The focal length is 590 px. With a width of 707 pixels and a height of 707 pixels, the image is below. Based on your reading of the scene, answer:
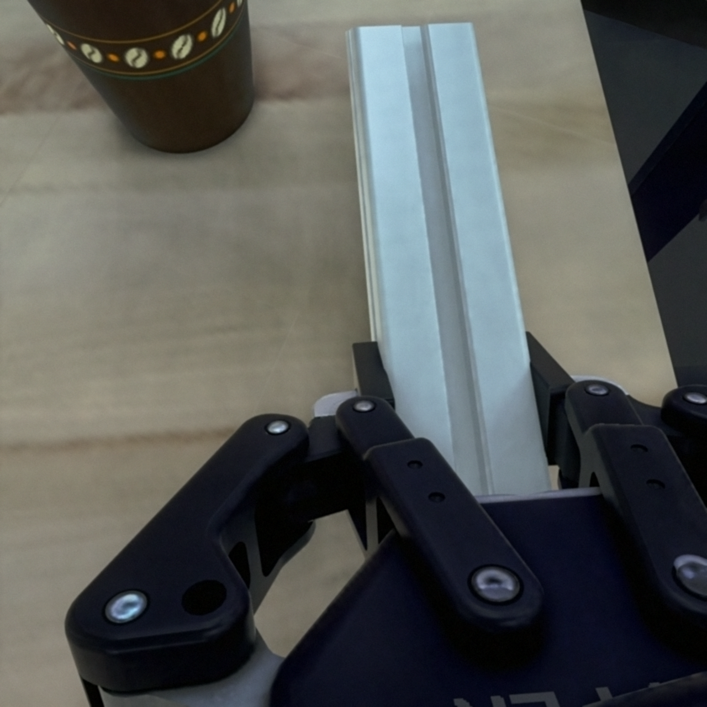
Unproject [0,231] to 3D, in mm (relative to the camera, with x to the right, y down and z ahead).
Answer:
(-140, -48, 233)

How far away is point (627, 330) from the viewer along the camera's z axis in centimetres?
22.2

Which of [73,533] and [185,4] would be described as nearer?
[185,4]

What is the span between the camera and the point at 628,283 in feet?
0.748

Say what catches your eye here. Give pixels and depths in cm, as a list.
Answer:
- silver metal rail (409, 204): 16.0 cm

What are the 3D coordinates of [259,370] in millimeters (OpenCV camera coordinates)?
(-35, 6, 216)

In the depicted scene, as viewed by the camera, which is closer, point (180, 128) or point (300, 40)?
point (180, 128)

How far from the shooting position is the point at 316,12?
0.269 metres

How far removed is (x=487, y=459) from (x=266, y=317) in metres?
0.112

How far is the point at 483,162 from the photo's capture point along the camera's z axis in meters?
0.164

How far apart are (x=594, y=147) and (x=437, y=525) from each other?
0.219 meters

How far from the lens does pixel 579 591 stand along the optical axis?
79 millimetres

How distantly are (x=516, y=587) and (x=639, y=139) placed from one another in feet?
4.804

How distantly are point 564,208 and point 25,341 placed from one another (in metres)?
0.216

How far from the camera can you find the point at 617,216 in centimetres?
23.7

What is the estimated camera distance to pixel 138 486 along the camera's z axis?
0.663 feet

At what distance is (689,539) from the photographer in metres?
0.078

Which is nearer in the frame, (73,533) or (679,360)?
(73,533)
